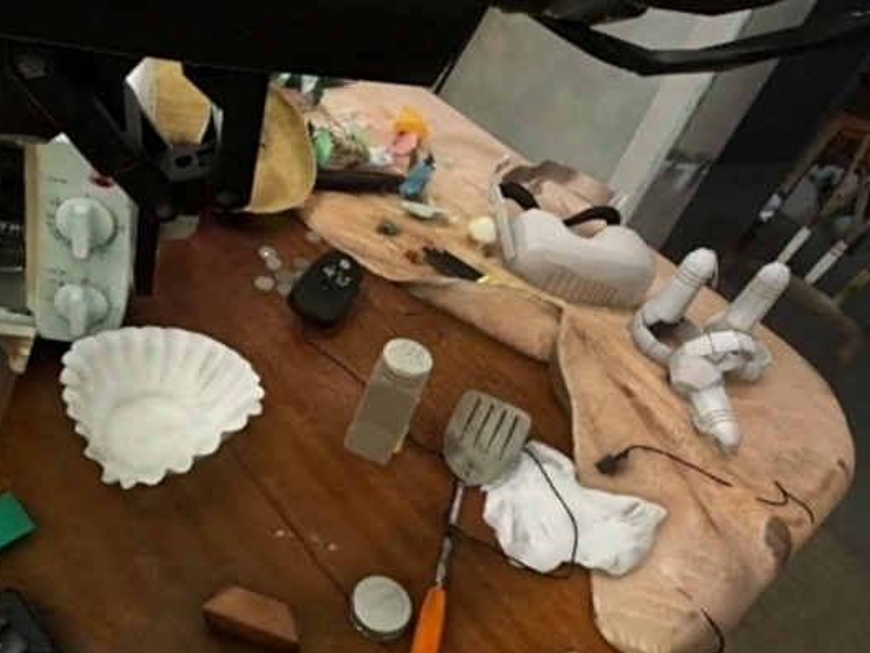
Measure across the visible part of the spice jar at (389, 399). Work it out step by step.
True size ≈ 4.2 cm
Endpoints: (365, 389), (414, 409)
Size in pixels = √((414 − 365)² + (409 − 389)²) = 53 px
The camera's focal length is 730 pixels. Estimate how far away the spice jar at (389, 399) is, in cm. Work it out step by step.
Distance from the camera = focal length × true size / size in pixels = 730 × 4.2 / 53 = 57.8 cm
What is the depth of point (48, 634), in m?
0.425
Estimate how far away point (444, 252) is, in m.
0.887
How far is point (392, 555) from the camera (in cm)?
55.5
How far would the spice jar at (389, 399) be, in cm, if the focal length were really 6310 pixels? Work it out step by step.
Distance from the camera = focal length × true size / size in pixels = 6310 × 4.2 / 53 = 500.0 cm
